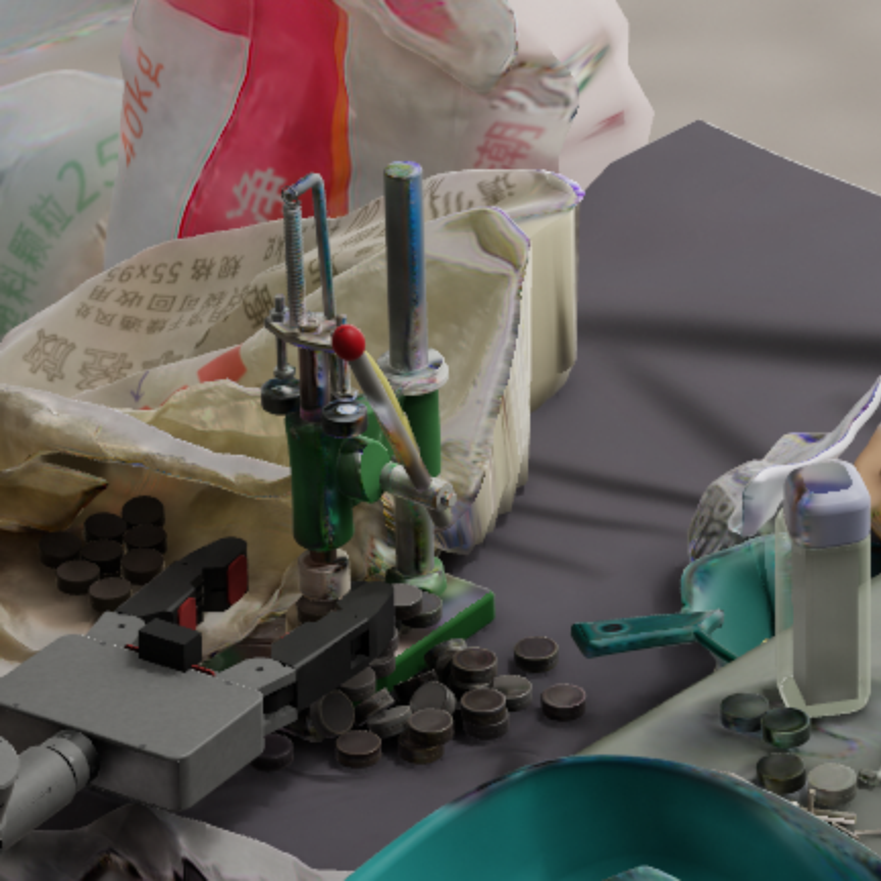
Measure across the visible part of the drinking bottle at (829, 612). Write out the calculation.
Real span: about 6.6 cm
Endpoints: (774, 612), (870, 612)
Span in the image = 870 - 774 = 96 px
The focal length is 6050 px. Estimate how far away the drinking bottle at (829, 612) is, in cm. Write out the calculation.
Depth = focal length * real span / span in the image = 6050 * 6.6 / 96 = 415.9 cm
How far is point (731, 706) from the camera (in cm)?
412.3
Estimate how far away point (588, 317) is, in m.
5.034
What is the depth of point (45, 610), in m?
4.623
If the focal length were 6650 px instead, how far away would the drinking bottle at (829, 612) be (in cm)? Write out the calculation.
Depth = focal length * real span / span in the image = 6650 * 6.6 / 96 = 457.2 cm
